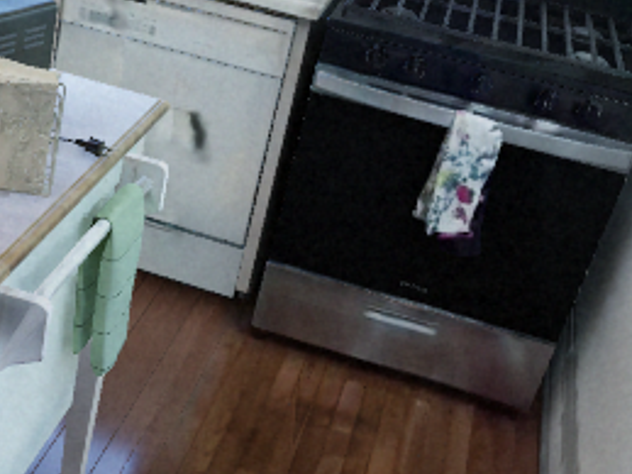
Would you say the napkin holder at (18,96) or pixel (303,328) is farther from the camera?
a) pixel (303,328)
b) the napkin holder at (18,96)
a
How distant is the napkin holder at (18,96) from pixel (494,211)?
a) 2.47 meters
b) 0.99 meters
c) 1.56 meters
d) 3.90 meters
c
Estimate, in the real 3D scene, the distance from pixel (84,84) to the green towel at (113,287).
a) 0.81 meters
b) 0.41 meters
b
Is pixel (233,401) less than 5.9 meters away from where the picture was taken?
a) No
b) Yes
b
Is the gap between the camera and the green towel at (113,287) smaller than 1 meter?
a) Yes
b) No
b
Along the optical axis, what's the offset from pixel (84,84) to pixel (494,211)?
a) 0.84 meters
b) 0.50 meters
a
So how far away from us is pixel (132,52) in this picture?
a) 0.75 meters
b) 1.46 meters
c) 0.39 meters
d) 2.84 meters
d
